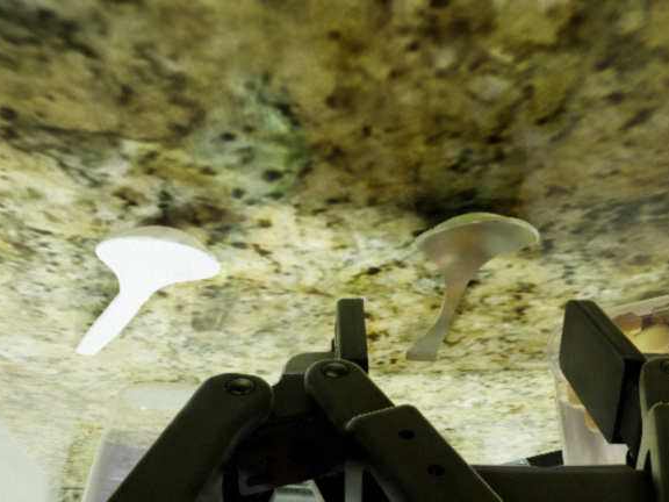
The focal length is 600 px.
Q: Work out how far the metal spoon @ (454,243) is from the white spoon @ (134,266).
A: Looks like 107 mm.
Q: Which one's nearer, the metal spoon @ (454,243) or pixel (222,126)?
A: Pixel (222,126) is the nearer one.
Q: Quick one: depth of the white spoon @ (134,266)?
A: Approximately 207 mm.
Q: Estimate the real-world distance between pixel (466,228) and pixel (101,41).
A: They're about 111 mm apart.
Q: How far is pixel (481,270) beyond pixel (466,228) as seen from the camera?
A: Pixel (481,270) is 31 mm farther back.
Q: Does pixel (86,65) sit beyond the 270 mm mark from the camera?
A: no
